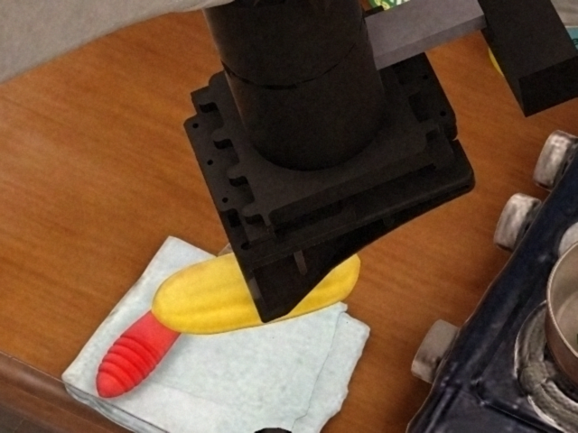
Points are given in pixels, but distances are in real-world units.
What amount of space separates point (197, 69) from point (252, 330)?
0.564 feet

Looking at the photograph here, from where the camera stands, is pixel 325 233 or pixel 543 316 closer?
pixel 325 233

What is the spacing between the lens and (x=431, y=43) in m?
0.876

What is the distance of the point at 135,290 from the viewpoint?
1.083 metres

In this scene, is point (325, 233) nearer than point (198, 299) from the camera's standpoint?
Yes

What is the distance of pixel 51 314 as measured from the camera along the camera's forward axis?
1.078 meters

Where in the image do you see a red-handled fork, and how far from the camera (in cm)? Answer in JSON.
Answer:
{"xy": [139, 354], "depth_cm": 104.1}

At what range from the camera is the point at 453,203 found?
3.716 ft

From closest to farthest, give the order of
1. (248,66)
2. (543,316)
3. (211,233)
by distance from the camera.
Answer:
(248,66)
(543,316)
(211,233)

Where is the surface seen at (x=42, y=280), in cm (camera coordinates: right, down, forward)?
(-11.8, 3.1, 109.0)

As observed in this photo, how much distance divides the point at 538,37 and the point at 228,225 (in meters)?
0.144

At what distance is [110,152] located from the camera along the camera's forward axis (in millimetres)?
1142

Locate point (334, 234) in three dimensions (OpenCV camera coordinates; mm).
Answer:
(18, 7, 898)

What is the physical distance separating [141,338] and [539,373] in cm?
18.3

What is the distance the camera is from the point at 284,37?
817 millimetres

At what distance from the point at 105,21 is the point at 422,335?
1.396ft

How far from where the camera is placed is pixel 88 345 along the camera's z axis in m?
1.064

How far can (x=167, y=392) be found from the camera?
104.5 cm
